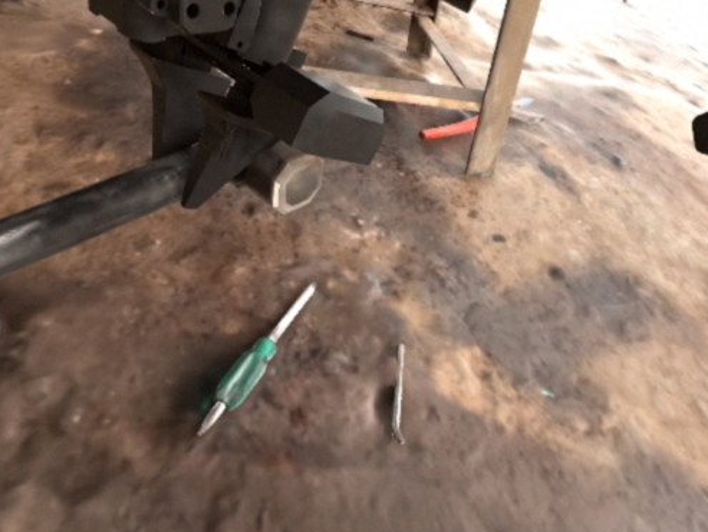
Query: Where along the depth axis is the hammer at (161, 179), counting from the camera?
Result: 31.7 centimeters
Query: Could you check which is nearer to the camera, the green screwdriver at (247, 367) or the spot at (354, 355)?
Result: the green screwdriver at (247, 367)
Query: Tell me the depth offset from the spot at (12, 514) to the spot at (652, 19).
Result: 128.7 centimeters
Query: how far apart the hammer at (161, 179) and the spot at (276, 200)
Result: 6.5 centimeters
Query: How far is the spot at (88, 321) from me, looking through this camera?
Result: 39.4 centimeters
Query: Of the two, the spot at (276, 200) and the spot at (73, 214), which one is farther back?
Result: the spot at (276, 200)
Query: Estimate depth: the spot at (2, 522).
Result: 28.3 centimeters
